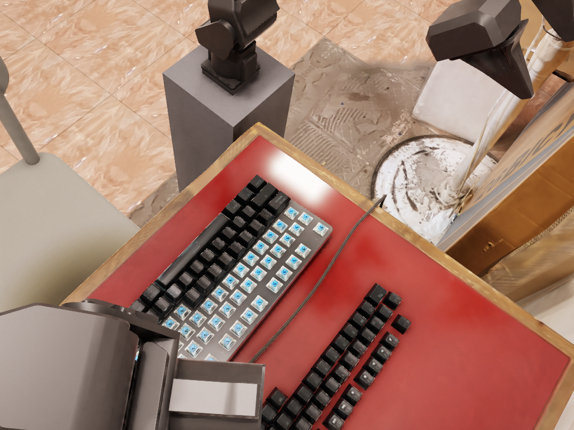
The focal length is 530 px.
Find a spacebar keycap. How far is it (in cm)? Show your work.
Position in the image: (202, 241)
Endpoints: (159, 286), (225, 216)
Size in the image = sqrt((225 - 159)^2 + (286 - 216)^2) = 96 px
Physical size: about 11.5 cm
Distance = focal length * physical size / size in the image = 530 * 11.5 / 96 = 63.5 cm
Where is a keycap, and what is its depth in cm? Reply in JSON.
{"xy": [148, 299], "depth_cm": 58.7}
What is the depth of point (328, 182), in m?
0.717
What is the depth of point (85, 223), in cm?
98.1
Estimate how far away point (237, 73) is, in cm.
74.5
